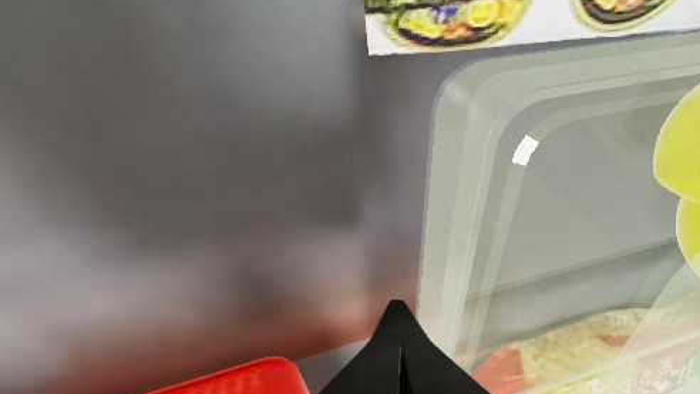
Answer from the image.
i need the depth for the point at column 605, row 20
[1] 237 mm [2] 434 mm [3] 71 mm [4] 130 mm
4
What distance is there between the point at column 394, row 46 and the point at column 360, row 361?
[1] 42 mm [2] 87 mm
2
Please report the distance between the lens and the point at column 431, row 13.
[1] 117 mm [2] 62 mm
1
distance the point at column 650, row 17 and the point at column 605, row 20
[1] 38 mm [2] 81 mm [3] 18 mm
3
